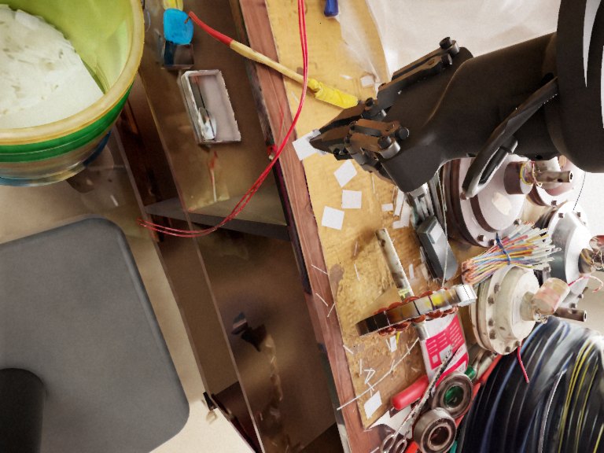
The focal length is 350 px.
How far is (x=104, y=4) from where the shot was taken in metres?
0.451

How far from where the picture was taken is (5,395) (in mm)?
586

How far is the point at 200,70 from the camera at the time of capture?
2.073 ft

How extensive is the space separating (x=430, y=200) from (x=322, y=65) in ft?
0.741

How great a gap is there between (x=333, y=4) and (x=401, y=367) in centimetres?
44.8

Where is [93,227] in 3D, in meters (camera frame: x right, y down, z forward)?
(-0.431, 0.002, 0.732)

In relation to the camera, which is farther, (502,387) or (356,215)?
(502,387)

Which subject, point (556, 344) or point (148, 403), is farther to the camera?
point (148, 403)

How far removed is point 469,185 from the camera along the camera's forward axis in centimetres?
14.0

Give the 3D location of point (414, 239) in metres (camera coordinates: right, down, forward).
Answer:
(0.152, 0.017, 0.478)

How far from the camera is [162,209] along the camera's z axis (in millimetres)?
817

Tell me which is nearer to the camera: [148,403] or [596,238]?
[596,238]

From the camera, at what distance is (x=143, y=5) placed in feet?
1.738

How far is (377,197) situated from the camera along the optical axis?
1.417 feet

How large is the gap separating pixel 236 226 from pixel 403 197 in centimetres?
22.9

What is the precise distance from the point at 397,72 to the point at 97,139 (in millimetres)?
426

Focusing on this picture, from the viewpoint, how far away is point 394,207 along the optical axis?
45.1cm
